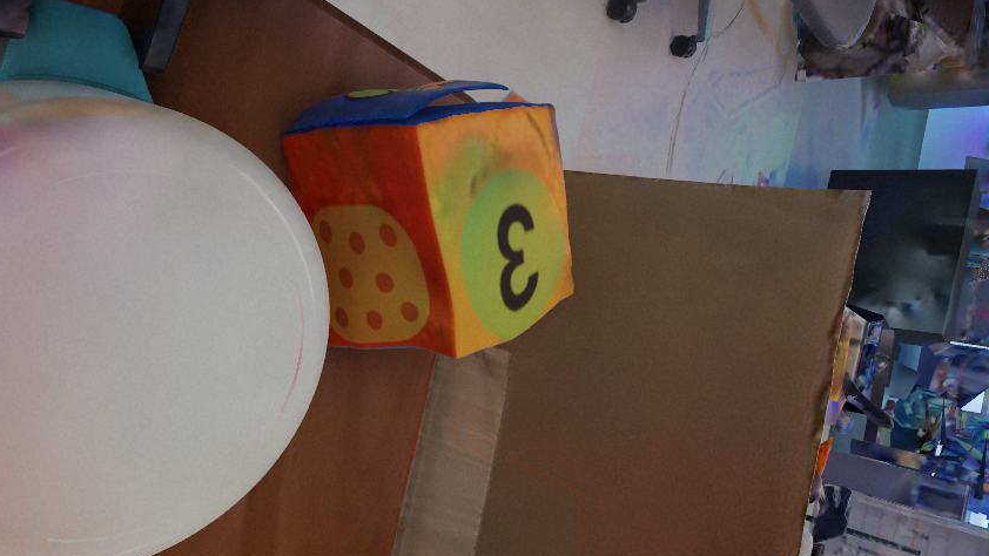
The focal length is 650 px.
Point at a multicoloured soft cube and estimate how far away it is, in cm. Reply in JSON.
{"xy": [473, 222], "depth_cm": 21.2}
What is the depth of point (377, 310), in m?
0.236
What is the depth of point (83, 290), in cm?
13.8
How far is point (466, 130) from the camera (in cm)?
20.9
